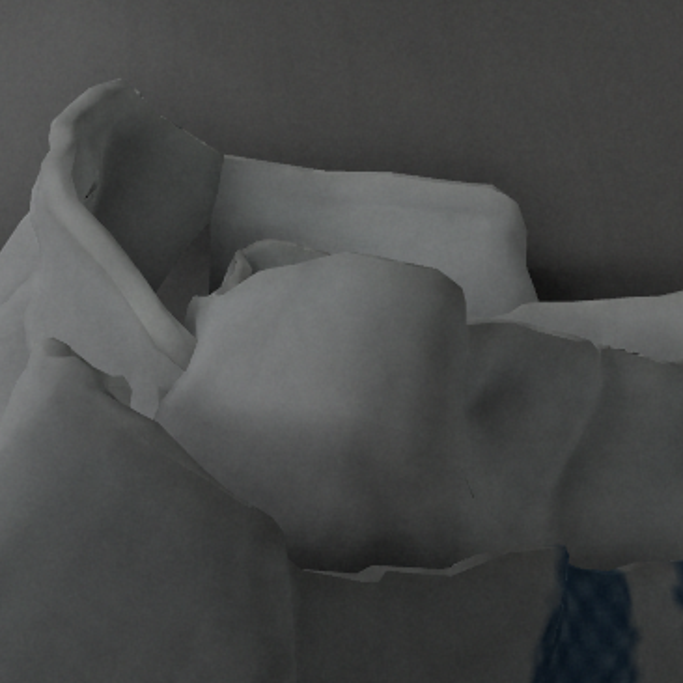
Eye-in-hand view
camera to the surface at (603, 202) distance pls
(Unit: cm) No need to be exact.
16
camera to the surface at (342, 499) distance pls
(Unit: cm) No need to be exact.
7
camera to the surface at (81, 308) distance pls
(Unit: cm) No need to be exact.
10
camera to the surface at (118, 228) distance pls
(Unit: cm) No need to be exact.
13
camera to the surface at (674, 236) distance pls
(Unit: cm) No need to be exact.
16
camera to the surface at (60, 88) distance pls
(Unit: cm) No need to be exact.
17
